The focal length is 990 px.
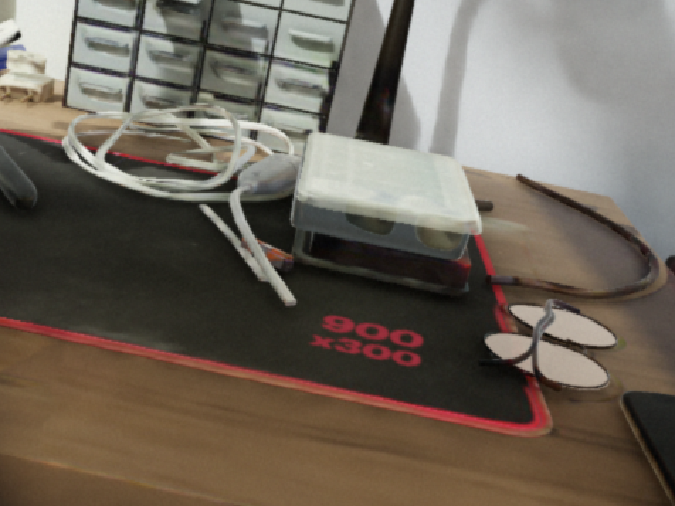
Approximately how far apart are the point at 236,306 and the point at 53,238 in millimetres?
116

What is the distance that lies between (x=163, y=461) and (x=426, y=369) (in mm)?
166

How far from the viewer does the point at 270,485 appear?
0.370 m

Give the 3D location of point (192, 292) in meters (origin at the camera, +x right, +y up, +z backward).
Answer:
(-0.077, -0.021, -0.514)

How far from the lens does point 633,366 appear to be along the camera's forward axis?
56.1 cm

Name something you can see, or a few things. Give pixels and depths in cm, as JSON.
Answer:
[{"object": "plastic parts box", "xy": [409, 187], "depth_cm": 61.5}]

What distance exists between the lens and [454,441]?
1.427 feet

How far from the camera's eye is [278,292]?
0.519 m

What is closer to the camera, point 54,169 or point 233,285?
point 233,285

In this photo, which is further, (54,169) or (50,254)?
(54,169)

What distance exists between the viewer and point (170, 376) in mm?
431

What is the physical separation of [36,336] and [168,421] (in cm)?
8.5

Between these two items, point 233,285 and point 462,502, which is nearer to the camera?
point 462,502

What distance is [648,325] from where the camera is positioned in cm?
62.9

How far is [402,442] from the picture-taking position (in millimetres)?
423

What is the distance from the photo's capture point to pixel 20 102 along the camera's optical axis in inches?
31.64

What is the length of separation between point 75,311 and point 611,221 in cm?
49.9

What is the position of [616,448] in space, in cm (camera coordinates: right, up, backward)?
(12.7, -9.0, -46.4)
